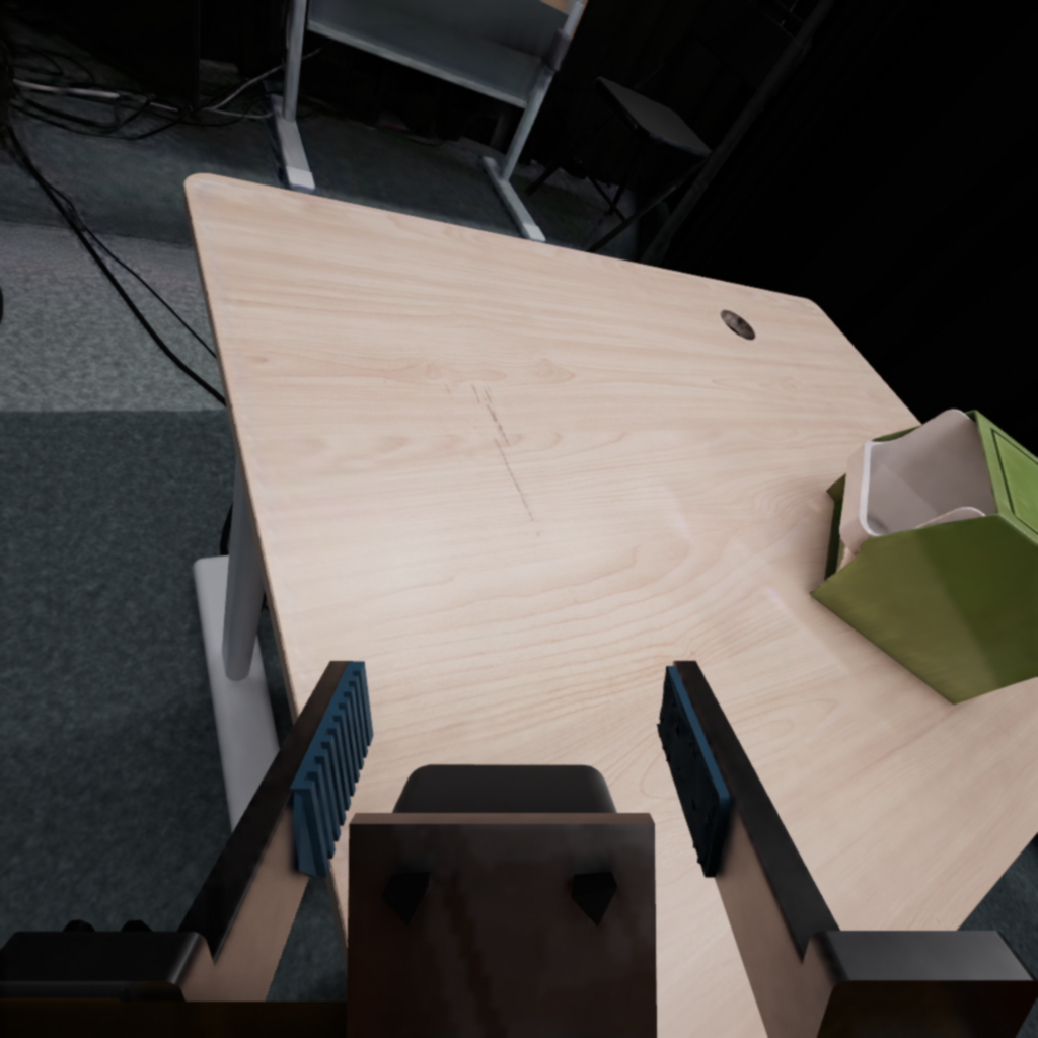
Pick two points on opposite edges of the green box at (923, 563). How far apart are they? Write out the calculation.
Real span: about 20.0 cm
Edge pixels: (923, 423), (923, 682)
Apparent span = 682 - 423 = 259 px
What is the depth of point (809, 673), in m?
0.375
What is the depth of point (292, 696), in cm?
23.7
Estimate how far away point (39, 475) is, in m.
0.831
